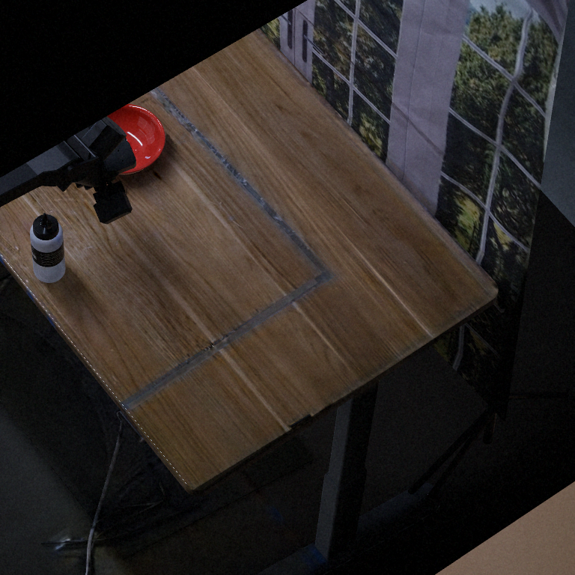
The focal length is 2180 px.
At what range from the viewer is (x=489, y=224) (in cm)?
416.5

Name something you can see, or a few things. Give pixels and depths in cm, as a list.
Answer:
- white bottle [54, 265]: 410.5 cm

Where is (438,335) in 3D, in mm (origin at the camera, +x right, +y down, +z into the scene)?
(287, 90, 4141)

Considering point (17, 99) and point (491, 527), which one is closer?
point (17, 99)

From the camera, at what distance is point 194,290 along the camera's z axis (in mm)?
4167

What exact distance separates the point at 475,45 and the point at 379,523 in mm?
1393

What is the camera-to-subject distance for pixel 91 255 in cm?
419.6

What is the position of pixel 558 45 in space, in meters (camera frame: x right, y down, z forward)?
(0.450, -0.403, 3.625)

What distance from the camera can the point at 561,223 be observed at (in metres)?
5.331

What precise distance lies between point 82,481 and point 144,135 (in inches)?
37.56

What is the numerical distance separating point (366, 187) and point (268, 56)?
1.220ft

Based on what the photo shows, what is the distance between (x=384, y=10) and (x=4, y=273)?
4.952ft

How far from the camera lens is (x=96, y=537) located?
4.830 meters

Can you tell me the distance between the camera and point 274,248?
4.223m

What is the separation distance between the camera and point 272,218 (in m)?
4.260

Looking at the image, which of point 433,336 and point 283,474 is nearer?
point 433,336

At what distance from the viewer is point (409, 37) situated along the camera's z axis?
401.1cm

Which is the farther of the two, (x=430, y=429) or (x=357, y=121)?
(x=430, y=429)
